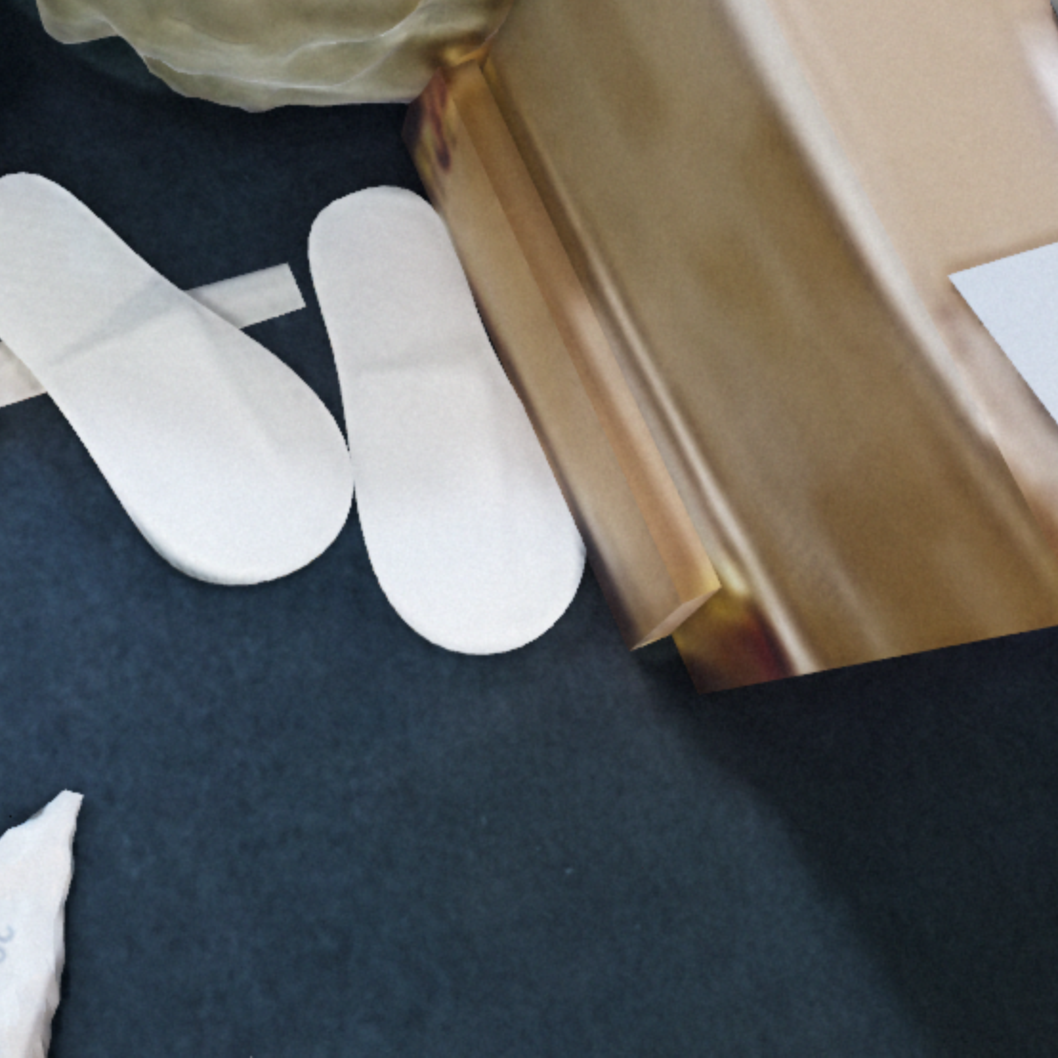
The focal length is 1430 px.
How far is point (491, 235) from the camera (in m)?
0.76
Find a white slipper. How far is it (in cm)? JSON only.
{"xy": [105, 354], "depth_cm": 76.5}
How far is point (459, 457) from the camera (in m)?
0.78
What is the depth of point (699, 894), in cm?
71.6
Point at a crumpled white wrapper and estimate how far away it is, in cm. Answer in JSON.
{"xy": [12, 955], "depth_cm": 63.9}
